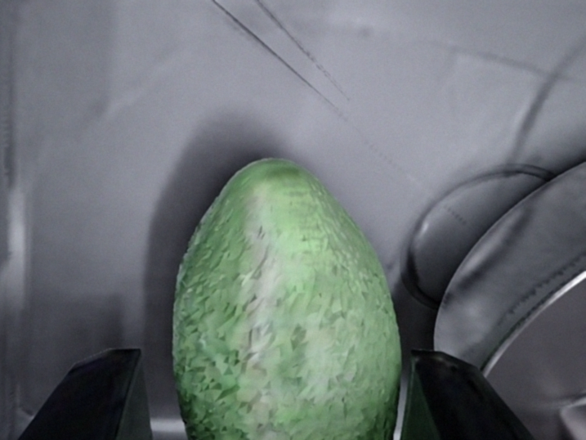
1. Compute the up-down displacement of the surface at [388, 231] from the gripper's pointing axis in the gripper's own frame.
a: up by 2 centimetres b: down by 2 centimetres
a
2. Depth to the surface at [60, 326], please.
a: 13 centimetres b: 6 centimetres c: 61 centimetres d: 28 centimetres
a
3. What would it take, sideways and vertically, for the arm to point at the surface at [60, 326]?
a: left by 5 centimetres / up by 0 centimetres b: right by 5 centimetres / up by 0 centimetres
a
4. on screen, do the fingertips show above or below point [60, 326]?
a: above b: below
b
